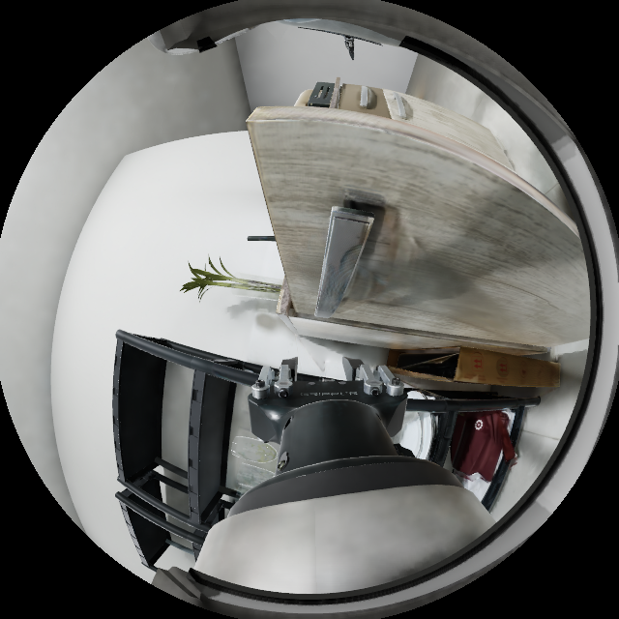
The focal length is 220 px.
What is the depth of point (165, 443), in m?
0.69
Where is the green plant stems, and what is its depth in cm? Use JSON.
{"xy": [209, 275], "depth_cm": 63.6}
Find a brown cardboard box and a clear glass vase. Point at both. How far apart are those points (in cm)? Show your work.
Brown cardboard box: at (483, 362), depth ≈ 38.3 cm
Clear glass vase: at (239, 281), depth ≈ 65.3 cm
Difference in the image plane ≈ 65.2 cm
Depth difference = 65.3 - 38.3 = 27.0 cm
Straight-line distance = √(difference in the image plane² + depth difference²) = √(65.2² + 27.0²) = 70.6 cm
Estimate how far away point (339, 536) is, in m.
0.02
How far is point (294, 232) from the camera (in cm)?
14.6
